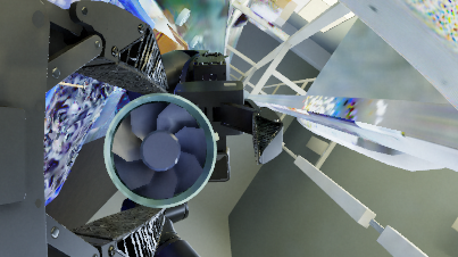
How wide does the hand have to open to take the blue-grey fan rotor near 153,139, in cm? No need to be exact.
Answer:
6 centimetres
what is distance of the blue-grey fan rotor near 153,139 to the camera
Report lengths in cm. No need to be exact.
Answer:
18 centimetres
